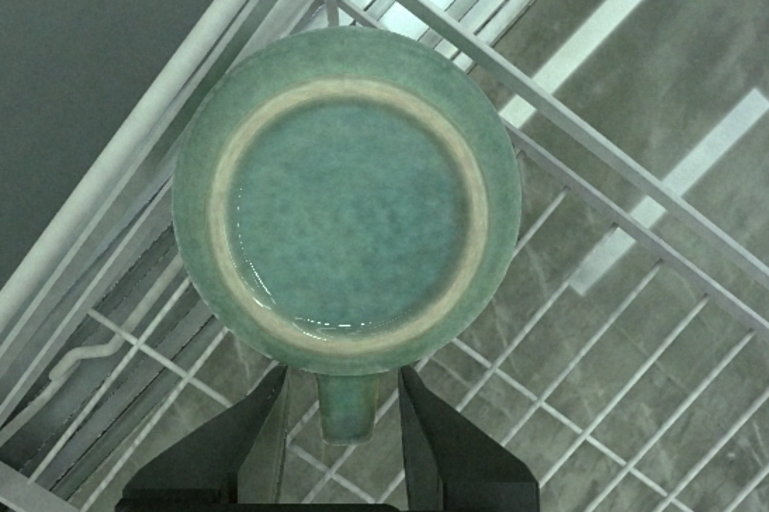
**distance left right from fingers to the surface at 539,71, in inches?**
right: 3.8 inches

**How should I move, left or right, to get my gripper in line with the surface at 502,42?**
right

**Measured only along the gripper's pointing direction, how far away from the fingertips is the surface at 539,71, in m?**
0.064 meters

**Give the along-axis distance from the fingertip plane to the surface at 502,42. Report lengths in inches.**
2.4 inches

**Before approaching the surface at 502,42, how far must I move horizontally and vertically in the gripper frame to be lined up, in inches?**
right: 3.1 inches, up: 6.1 inches

